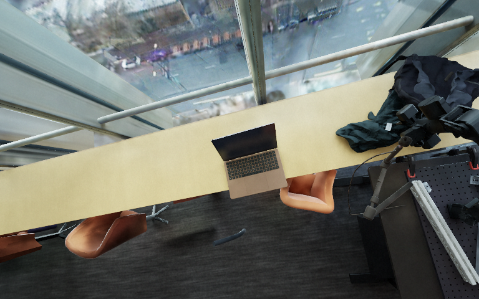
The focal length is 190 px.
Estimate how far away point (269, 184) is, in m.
1.043
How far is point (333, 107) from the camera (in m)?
1.061
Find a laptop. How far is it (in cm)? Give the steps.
Position in the image: (237, 146)
Opposite edges: (225, 170), (279, 154)
Span in pixels = √((279 − 225)² + (170 − 154)²) = 56 px
Actual span ≈ 32.3 cm
Distance = focal length × actual span ÷ span in pixels = 190 × 32.3 ÷ 56 = 109.6 cm
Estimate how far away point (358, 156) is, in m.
1.002
